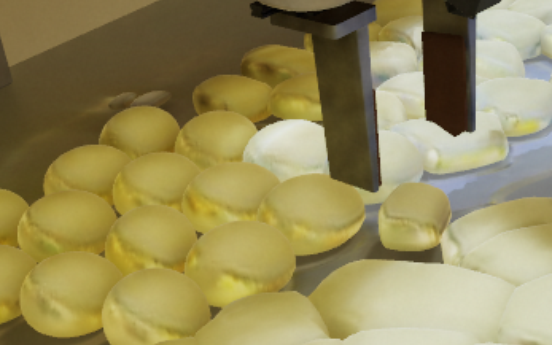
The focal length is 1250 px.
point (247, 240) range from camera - 561 millimetres.
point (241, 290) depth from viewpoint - 553 millimetres.
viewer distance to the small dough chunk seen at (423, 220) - 576 millimetres.
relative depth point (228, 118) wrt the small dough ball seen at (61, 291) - 157 millimetres.
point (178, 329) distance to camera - 525 millimetres.
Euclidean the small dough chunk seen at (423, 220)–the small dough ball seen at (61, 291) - 167 millimetres.
